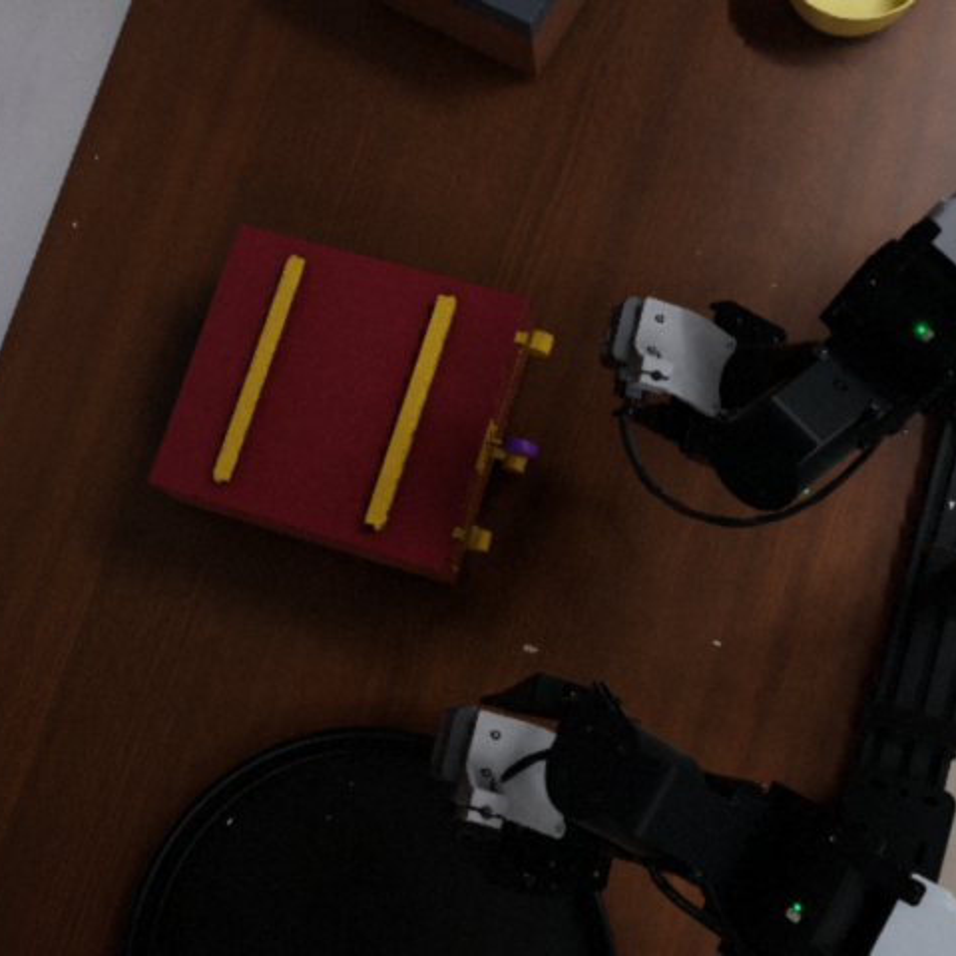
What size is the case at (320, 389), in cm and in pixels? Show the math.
Physical span ~ 23.2 cm
Edge pixels: (193, 350), (485, 440)
Apparent span = sqrt((485 - 193)**2 + (440 - 350)**2) = 306 px
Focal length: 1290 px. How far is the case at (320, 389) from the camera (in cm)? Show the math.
Distance from the camera = focal length * physical span / apparent span = 1290 * 23.2 / 306 = 97.8 cm
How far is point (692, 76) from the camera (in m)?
1.05
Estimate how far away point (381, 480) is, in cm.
91.9
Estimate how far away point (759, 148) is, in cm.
102.6
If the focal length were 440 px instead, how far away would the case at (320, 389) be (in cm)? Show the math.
Distance from the camera = focal length * physical span / apparent span = 440 * 23.2 / 306 = 33.4 cm
